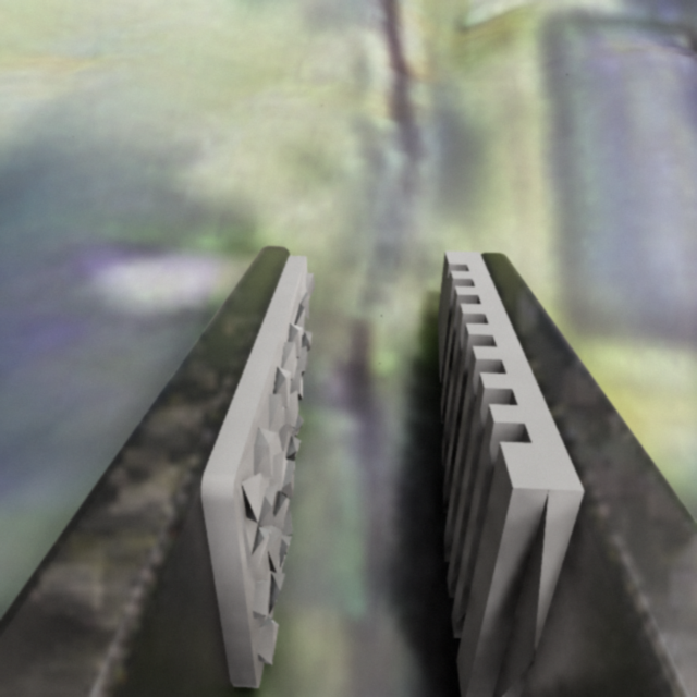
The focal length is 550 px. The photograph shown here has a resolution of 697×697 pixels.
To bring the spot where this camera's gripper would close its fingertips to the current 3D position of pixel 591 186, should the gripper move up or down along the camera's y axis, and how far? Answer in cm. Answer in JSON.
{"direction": "up", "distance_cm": 2.0}

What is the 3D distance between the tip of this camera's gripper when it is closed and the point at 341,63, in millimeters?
42

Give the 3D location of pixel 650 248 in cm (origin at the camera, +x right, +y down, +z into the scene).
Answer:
(3.8, -1.2, 6.8)

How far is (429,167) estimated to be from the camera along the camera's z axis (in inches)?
2.98

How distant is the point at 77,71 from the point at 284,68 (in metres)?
0.028

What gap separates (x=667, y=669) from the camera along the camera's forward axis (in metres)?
0.023

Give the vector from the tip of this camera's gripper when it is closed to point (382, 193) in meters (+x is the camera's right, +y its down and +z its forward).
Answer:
(0.001, -0.019, 0.002)

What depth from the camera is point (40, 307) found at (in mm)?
60

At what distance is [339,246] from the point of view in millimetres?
69

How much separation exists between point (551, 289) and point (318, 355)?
31 millimetres

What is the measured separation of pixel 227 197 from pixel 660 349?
57mm

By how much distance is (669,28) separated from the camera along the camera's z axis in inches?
3.44

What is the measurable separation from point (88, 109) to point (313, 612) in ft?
0.218

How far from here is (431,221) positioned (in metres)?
0.073

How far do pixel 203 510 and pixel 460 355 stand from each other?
0.094 ft

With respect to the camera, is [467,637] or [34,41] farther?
[34,41]

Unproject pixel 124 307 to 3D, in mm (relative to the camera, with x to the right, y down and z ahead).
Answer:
(-25, -5, 62)

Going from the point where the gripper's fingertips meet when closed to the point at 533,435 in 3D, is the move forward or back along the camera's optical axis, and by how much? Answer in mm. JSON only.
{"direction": "back", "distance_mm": 35}

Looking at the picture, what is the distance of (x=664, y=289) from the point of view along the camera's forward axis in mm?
67

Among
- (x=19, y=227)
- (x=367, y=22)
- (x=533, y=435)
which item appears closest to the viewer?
(x=533, y=435)

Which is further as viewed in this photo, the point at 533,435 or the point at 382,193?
the point at 382,193

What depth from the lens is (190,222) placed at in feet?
0.227

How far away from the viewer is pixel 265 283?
0.056 m

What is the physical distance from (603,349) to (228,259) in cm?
4.7

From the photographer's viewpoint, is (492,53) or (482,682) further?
(492,53)

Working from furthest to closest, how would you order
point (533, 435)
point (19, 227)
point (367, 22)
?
point (367, 22)
point (19, 227)
point (533, 435)

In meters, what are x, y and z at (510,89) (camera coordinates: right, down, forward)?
(0.024, -0.038, 0.082)
